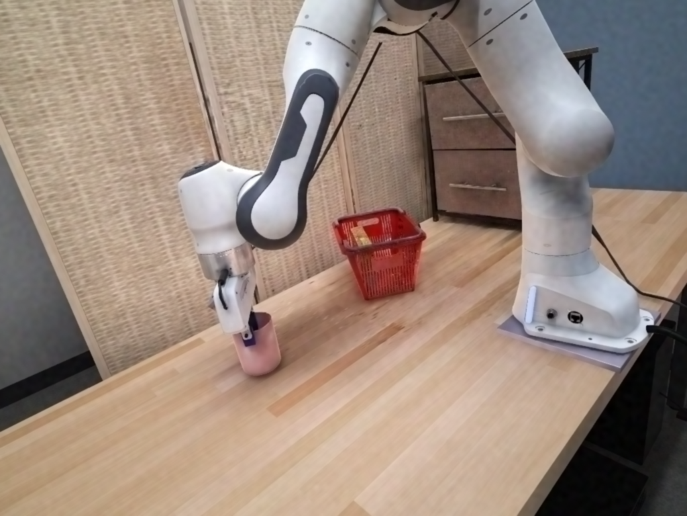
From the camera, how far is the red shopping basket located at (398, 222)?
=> 1.178 m
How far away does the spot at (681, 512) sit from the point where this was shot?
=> 1.196 m
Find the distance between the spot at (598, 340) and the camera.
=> 0.695 m
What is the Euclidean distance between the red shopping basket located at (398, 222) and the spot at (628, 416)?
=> 0.946 m
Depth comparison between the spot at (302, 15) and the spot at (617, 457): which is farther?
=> The spot at (617, 457)
